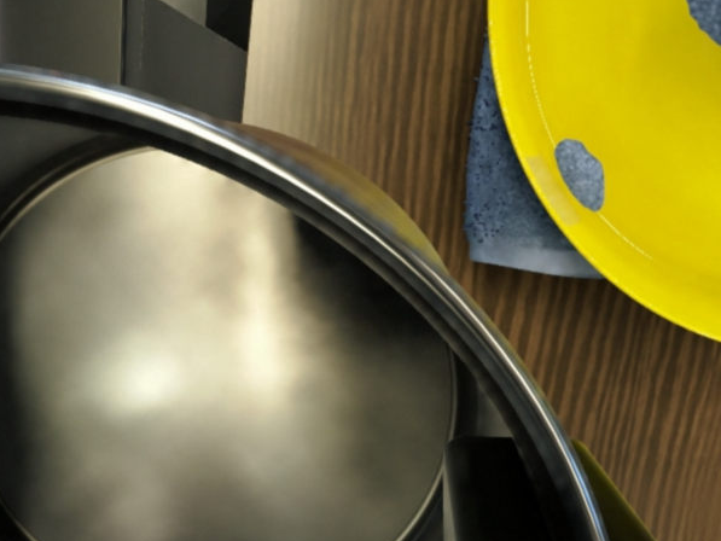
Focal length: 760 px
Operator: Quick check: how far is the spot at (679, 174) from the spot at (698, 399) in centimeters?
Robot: 8.6 cm
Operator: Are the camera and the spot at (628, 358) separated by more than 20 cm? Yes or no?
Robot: Yes
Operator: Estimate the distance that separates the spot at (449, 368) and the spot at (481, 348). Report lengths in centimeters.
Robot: 7.3 cm
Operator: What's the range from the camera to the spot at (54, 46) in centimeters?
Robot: 20.6 cm
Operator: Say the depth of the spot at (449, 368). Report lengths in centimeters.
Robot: 12.3 cm
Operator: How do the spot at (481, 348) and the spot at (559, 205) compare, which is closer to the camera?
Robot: The spot at (481, 348)
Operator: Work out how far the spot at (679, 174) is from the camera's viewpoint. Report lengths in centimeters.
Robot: 20.9 cm
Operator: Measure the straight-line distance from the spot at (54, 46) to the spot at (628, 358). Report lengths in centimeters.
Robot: 19.9 cm
